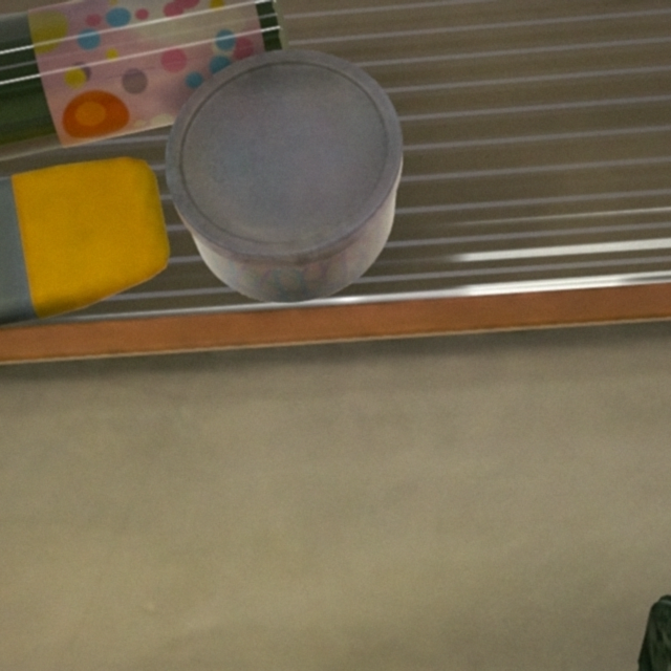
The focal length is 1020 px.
gripper advance to level with point (399, 580) ... 12.3 centimeters.
forward gap from fingertips along the tool axis to point (434, 591) ... 12.0 centimeters.
end effector lateral offset to point (399, 580) ... Right: 3.2 centimeters.
fingertip distance (point (243, 481)) ... 19.5 centimeters.
sideways move to point (434, 591) ... Right: 4.1 centimeters.
